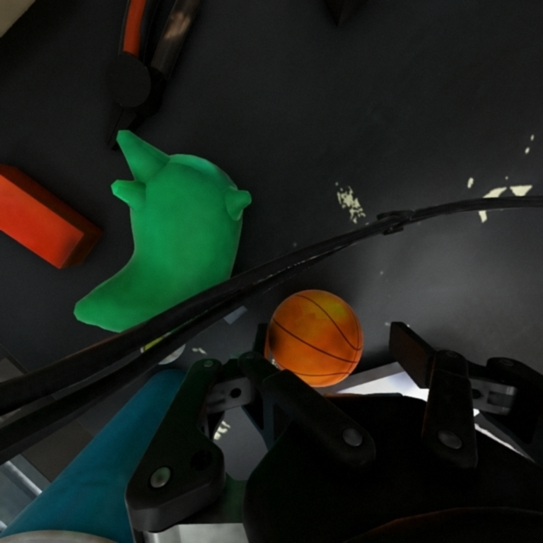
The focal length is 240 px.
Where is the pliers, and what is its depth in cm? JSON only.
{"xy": [129, 85], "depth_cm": 14.5}
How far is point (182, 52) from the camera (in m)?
0.155
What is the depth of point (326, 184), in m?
0.172
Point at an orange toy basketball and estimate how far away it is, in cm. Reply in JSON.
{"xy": [322, 331], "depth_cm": 13.2}
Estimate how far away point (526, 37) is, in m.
0.153
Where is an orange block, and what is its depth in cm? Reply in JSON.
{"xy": [32, 211], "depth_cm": 15.7}
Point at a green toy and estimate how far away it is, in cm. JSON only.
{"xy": [160, 275], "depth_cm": 12.6}
